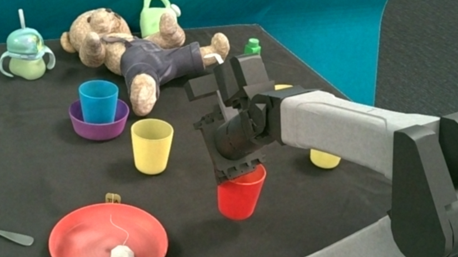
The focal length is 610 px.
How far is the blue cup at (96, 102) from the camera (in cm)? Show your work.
Physical span ~ 7.0 cm
Edges: (80, 102), (116, 102)
Apparent span = 116 - 80 = 36 px
Distance from the camera = focal length * physical span / apparent span = 610 * 7.0 / 36 = 118.6 cm
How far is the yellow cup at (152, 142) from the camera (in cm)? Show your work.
Physical span ~ 10.4 cm
Edges: (152, 118), (152, 174)
Apparent span = 174 - 118 = 56 px
Distance from the camera = focal length * physical span / apparent span = 610 * 10.4 / 56 = 113.3 cm
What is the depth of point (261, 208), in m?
1.088
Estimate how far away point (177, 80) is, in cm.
146.6
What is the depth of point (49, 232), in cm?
97.9
